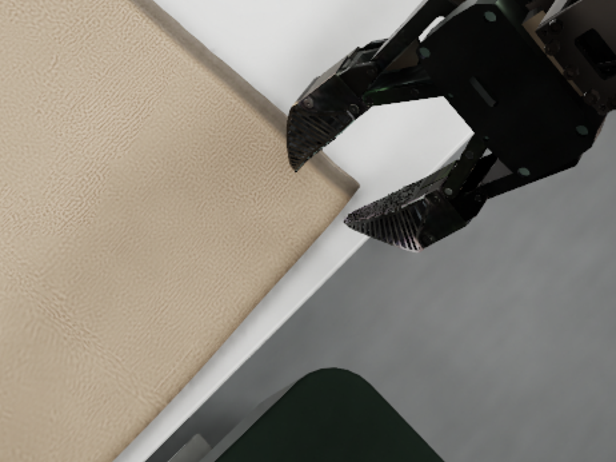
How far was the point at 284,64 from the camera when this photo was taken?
625mm

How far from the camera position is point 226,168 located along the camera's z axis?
592 millimetres

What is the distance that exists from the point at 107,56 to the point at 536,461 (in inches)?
40.17

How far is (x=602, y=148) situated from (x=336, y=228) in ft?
3.527

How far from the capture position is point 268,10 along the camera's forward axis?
0.633m

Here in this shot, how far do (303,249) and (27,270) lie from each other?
0.154m

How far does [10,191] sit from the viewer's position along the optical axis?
0.557 m

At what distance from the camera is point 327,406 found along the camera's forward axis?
1045 mm

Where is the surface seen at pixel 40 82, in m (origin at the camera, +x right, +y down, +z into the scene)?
(-0.150, -0.083, 0.579)

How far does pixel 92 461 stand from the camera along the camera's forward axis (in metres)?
0.526

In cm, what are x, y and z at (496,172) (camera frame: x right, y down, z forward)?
(8.8, -2.7, 49.9)

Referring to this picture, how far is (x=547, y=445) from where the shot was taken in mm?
1434

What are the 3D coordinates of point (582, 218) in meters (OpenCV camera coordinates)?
(0.395, -0.017, 1.547)

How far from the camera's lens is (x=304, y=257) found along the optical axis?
1.949 ft

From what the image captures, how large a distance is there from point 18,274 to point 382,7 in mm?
277

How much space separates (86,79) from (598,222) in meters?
1.110

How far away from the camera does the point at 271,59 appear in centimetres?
62.4
